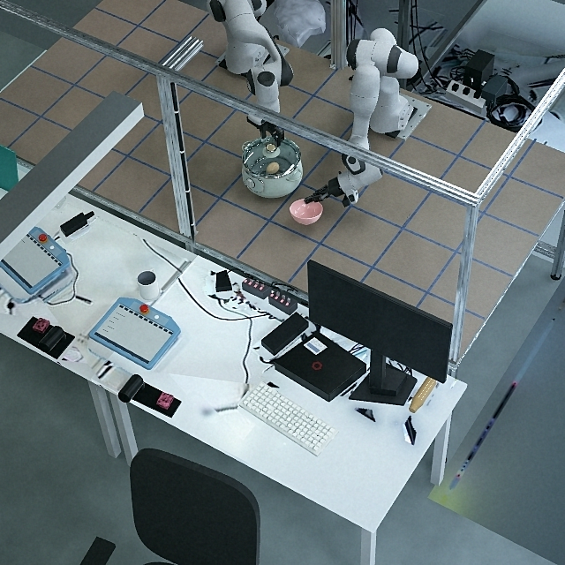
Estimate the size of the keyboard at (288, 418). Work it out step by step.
Real size ≈ 35.4 cm
Edge pixels: (249, 393), (328, 443)
Apparent size = √((328 − 249)² + (443 − 393)²) = 93 px
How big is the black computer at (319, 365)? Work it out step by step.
Real size ≈ 26.0 cm
Edge pixels: (292, 347), (349, 385)
Apparent size = √((349 − 292)² + (385 − 347)²) = 69 px
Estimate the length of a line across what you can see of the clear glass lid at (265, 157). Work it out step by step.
Real size ≈ 24.2 cm
Edge pixels: (241, 157), (301, 157)
Apparent size = 301 − 241 = 60 px
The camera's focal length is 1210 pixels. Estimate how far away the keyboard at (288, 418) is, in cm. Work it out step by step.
Distance = focal length × real size / apparent size = 1210 × 35.4 / 93 = 460.6 cm
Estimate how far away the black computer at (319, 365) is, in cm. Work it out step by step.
Distance = focal length × real size / apparent size = 1210 × 26.0 / 69 = 455.9 cm
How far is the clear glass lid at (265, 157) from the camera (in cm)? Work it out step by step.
Distance = focal length × real size / apparent size = 1210 × 24.2 / 60 = 488.0 cm
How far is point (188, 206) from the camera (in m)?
4.695
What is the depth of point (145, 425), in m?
5.199
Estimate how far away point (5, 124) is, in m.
5.331
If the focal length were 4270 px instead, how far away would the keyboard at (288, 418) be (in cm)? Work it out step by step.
Distance = focal length × real size / apparent size = 4270 × 35.4 / 93 = 1625.4 cm
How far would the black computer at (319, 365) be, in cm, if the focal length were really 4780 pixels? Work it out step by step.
Distance = focal length × real size / apparent size = 4780 × 26.0 / 69 = 1801.2 cm
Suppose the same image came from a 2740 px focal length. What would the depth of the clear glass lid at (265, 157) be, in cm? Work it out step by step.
Distance = focal length × real size / apparent size = 2740 × 24.2 / 60 = 1105.1 cm
